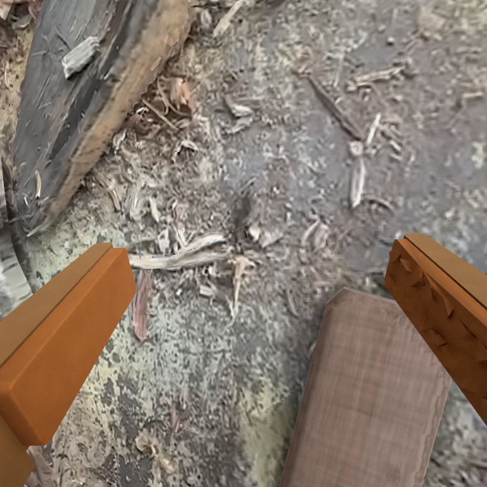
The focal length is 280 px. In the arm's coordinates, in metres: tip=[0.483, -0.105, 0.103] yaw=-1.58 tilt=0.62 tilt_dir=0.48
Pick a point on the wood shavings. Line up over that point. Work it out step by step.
Wood shavings: at (175, 99)
Going straight down, the gripper lands at: (305, 261)
Gap right in the picture ≈ -0.069 m
Gap up in the picture ≈ 0.096 m
Picture right, in the arm's axes = (cos(yaw), sin(yaw)) = (cos(-1.58), sin(-1.58)) = (-0.009, -1.000)
Picture up, in the arm's axes = (-sin(yaw), cos(yaw)) = (1.000, -0.009)
Move = gap right · picture right + gap up · picture up = -0.069 · (-0.009, -1.000) + 0.096 · (1.000, -0.009) = (0.097, 0.068) m
Goal = tip + move = (0.483, -0.105) + (0.097, 0.068) = (0.580, -0.037) m
Length of the move = √(0.097² + 0.068²) = 0.118 m
Already lined up (within 0.02 m)? 0.118 ≥ 0.02, so no
